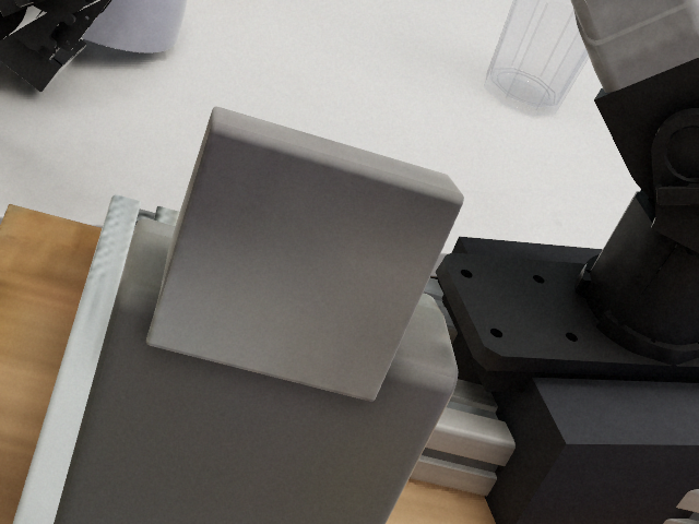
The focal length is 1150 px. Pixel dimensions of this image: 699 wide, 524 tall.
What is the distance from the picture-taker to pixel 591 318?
0.547 meters

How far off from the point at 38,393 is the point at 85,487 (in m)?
0.208

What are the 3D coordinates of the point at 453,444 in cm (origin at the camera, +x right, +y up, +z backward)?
(4.8, -8.4, -53.0)

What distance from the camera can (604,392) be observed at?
53.1cm

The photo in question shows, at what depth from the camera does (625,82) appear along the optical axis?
0.480m

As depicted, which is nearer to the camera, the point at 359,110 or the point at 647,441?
the point at 647,441

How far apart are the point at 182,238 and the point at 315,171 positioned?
0.035 m

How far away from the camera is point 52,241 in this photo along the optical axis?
0.598 m

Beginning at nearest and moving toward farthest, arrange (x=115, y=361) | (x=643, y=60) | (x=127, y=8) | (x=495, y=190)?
(x=115, y=361) → (x=643, y=60) → (x=127, y=8) → (x=495, y=190)

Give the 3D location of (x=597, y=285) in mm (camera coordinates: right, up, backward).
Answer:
(118, -11, -549)

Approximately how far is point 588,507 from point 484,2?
70.3 centimetres

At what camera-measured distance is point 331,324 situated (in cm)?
28.2

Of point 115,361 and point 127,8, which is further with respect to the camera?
point 127,8

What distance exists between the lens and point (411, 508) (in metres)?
0.534

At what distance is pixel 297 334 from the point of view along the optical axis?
283 millimetres

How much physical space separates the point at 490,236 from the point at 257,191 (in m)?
0.558

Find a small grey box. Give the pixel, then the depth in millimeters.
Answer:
(292, 297), 277 millimeters

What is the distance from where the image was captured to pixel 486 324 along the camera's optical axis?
0.516 meters
